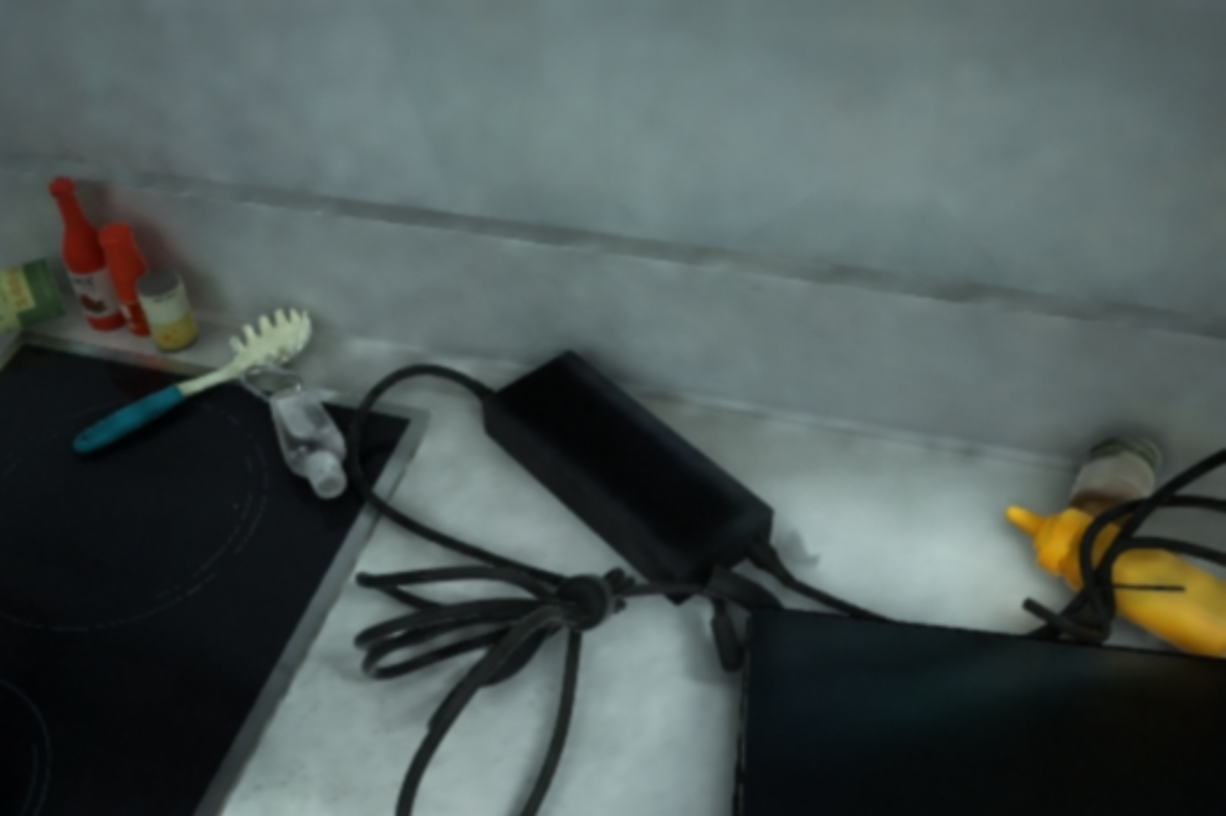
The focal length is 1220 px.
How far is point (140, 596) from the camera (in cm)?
65.2
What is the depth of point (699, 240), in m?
0.670
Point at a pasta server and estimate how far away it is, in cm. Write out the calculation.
Location: (117, 424)
Edges: (78, 450), (309, 319)
Span in the image = sqrt((309 - 78)^2 + (450 - 319)^2) = 266 px
Real span ≈ 16.7 cm
Distance from the camera = focal length * real span / span in the image = 1220 * 16.7 / 266 = 76.6 cm
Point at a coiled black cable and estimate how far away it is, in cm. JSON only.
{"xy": [580, 612], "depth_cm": 55.2}
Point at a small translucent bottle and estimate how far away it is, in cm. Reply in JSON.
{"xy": [303, 449], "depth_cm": 68.8}
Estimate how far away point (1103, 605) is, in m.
0.573
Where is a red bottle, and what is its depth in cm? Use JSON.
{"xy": [115, 245], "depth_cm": 76.6}
